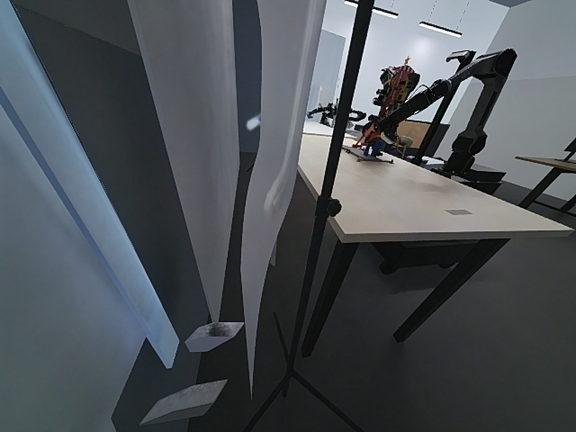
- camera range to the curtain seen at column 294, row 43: 39.2 cm
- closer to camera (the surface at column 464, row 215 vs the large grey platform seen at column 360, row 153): the surface at column 464, row 215
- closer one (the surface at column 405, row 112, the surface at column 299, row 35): the surface at column 299, row 35
